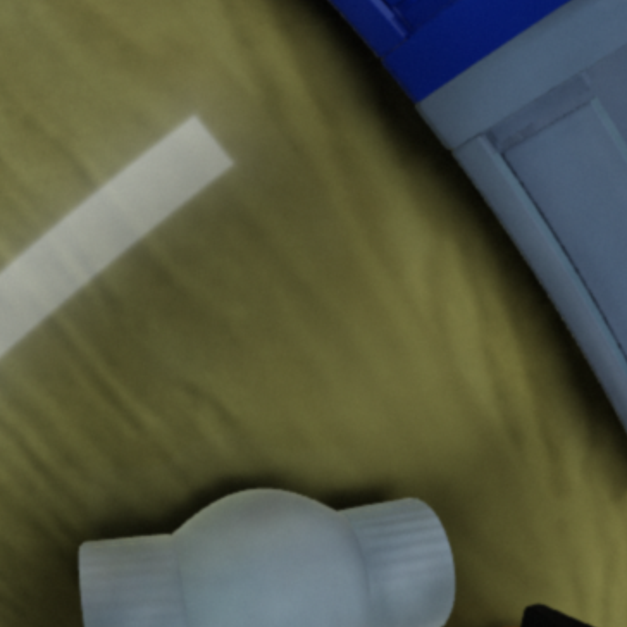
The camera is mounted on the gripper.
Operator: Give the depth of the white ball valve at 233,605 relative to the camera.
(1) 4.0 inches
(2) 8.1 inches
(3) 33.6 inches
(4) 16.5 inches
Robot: 1
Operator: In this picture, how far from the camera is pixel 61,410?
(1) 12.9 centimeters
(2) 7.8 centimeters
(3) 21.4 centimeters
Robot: 1
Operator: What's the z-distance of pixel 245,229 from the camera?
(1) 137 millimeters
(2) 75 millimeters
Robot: 1
